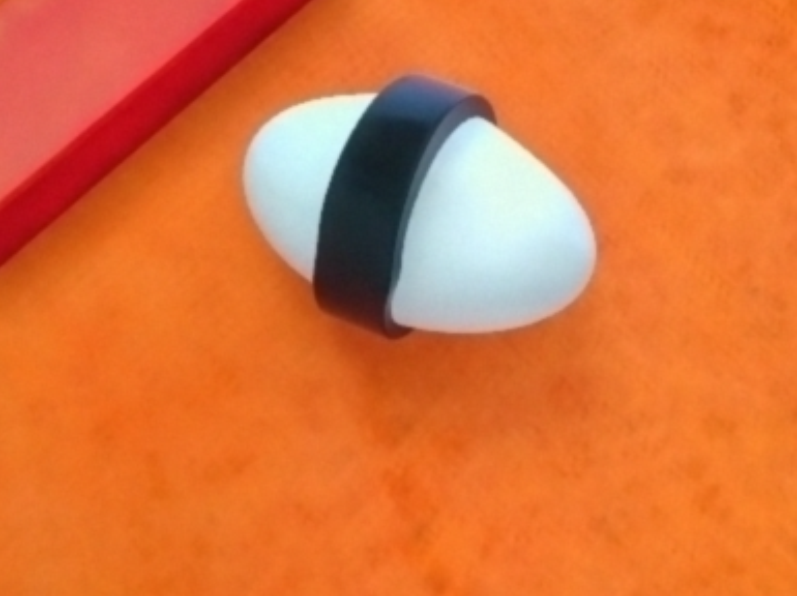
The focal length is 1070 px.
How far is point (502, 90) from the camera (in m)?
0.202
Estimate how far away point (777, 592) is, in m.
0.173
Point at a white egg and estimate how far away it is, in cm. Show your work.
Pixel: (346, 181)
Edges: (277, 251), (555, 176)
Apparent span = √((555 - 277)² + (251 - 176)²) = 288 px
Physical span ≈ 4.3 cm
Depth = focal length · physical span / apparent span = 1070 · 4.3 / 288 = 16.0 cm
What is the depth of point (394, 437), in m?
0.173
